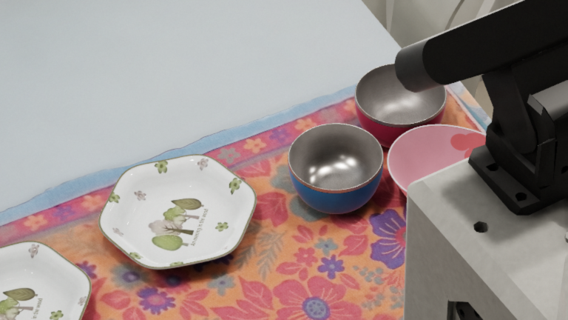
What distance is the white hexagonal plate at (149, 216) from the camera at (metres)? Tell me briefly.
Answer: 1.91m from the camera.
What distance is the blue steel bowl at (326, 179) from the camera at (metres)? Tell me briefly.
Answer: 1.93m from the camera.
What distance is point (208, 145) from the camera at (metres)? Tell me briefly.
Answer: 2.01m from the camera.
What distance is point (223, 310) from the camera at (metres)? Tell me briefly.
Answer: 1.80m from the camera.
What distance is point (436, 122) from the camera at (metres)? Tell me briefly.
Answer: 1.95m from the camera.
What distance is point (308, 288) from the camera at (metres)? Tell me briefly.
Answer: 1.82m from the camera.
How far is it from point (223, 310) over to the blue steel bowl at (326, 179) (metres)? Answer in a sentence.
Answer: My estimate is 0.24m.
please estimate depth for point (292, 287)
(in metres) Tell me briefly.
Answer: Somewhere near 1.82m.
